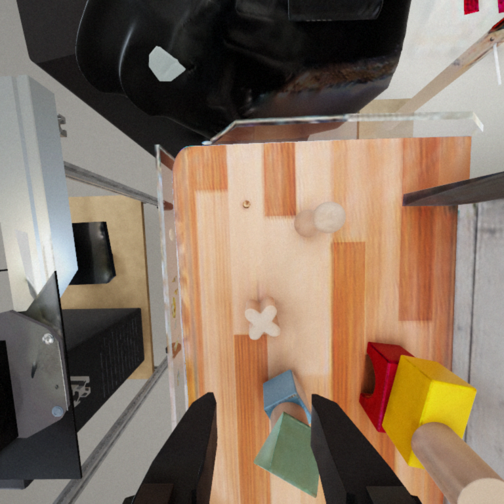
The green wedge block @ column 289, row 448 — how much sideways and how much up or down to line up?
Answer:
right 16 mm, then down 38 mm
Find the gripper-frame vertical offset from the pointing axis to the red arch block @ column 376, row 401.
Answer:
down 49 mm
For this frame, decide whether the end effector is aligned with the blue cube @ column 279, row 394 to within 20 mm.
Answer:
no
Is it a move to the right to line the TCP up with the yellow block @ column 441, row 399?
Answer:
yes
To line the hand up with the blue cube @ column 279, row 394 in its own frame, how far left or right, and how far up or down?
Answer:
right 17 mm, then down 45 mm
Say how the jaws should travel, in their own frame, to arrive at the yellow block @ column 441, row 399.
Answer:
right 113 mm, then down 16 mm, then forward 29 mm
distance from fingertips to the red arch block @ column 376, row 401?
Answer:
about 126 mm
